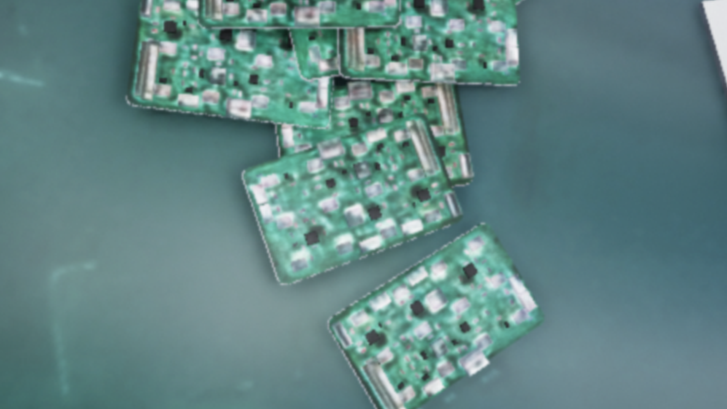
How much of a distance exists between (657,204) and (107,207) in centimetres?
21.3

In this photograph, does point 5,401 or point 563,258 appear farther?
point 563,258

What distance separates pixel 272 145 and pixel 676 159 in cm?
16.4

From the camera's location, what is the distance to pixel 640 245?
0.23m

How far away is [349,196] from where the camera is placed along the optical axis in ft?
0.68

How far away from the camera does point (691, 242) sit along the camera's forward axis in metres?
0.23

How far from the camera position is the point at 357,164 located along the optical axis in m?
0.20

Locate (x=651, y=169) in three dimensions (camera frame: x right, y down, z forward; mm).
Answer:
(117, -14, 232)

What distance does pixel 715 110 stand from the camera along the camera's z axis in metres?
0.24

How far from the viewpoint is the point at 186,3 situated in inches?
7.88

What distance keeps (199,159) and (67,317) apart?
0.07 metres

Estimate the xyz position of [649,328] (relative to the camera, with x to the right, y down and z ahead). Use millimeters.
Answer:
(112, 49, 224)

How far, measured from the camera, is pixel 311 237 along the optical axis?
201 mm

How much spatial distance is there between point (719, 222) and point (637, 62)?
0.07 meters

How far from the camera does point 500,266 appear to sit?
0.21 metres

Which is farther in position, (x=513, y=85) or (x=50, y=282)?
(x=513, y=85)
